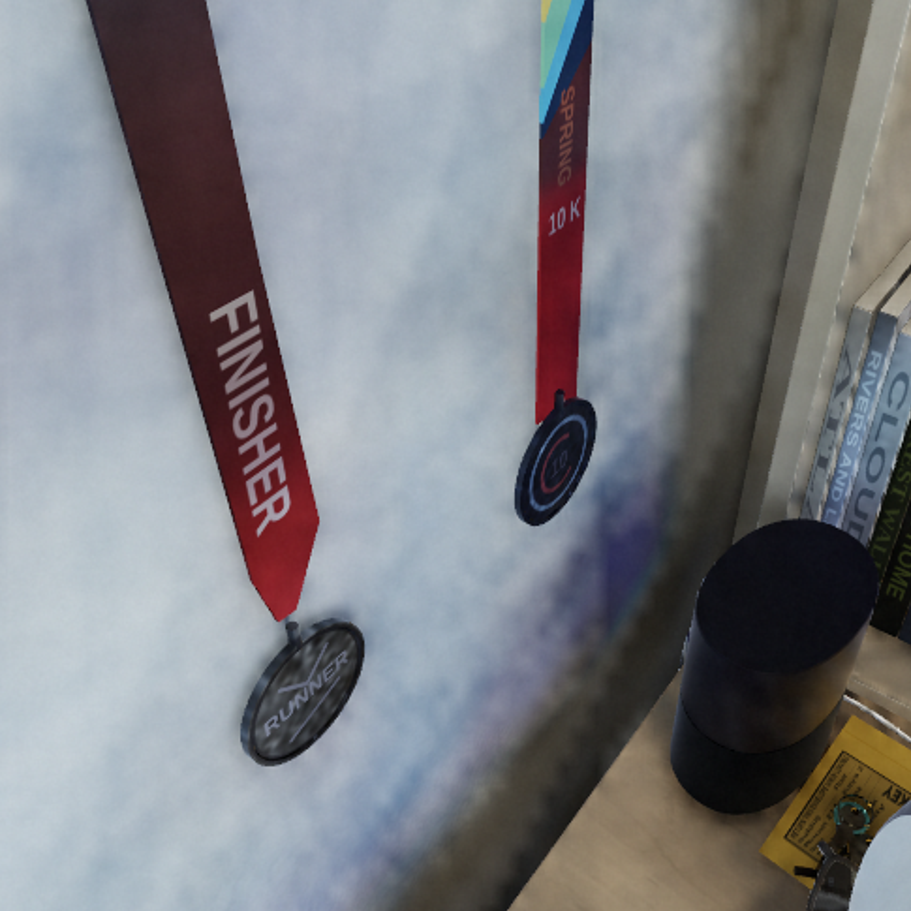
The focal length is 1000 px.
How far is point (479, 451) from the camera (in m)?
0.548
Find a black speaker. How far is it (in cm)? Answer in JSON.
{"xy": [733, 701], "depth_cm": 59.1}
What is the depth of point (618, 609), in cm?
86.3
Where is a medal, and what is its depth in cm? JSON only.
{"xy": [564, 215], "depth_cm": 52.0}
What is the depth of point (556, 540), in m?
0.688
